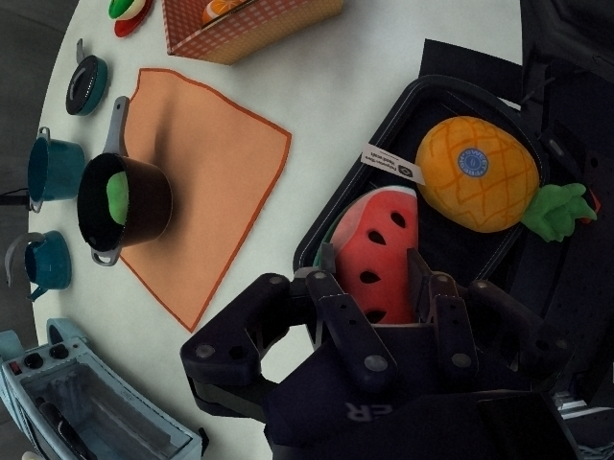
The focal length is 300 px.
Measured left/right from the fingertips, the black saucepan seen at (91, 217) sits thirty-two centimetres to the left.
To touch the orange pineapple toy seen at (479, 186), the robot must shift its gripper eight centimetres to the right, four centimetres up and three centimetres forward.
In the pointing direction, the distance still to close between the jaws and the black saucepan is thirteen centimetres.
